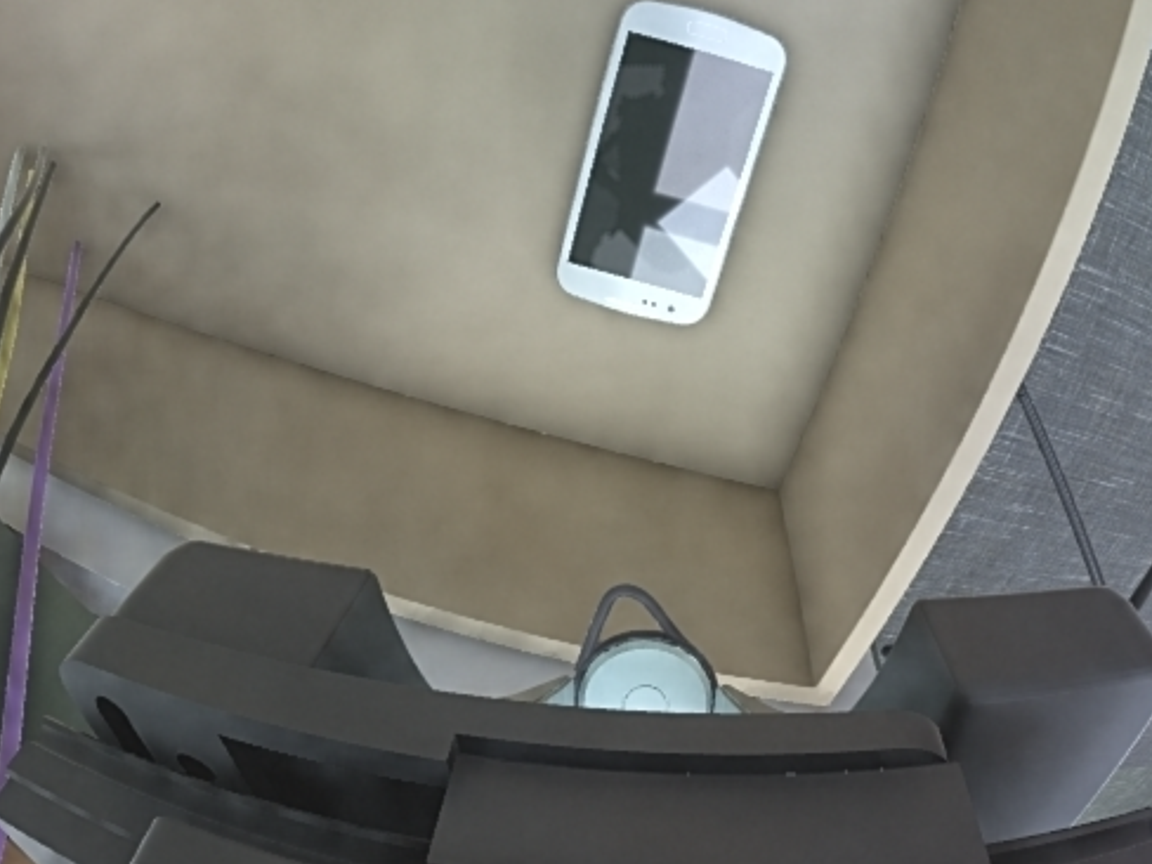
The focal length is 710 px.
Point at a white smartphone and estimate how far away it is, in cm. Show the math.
Location: (636, 178)
Edges: (587, 137), (748, 186)
Size in pixels = √((748 − 587)² + (186 − 137)²) = 168 px
Physical size ≈ 6.7 cm
Distance from the camera = focal length × physical size ÷ size in pixels = 710 × 6.7 ÷ 168 = 28.3 cm
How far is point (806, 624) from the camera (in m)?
0.26
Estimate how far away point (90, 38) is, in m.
0.26
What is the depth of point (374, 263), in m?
0.30
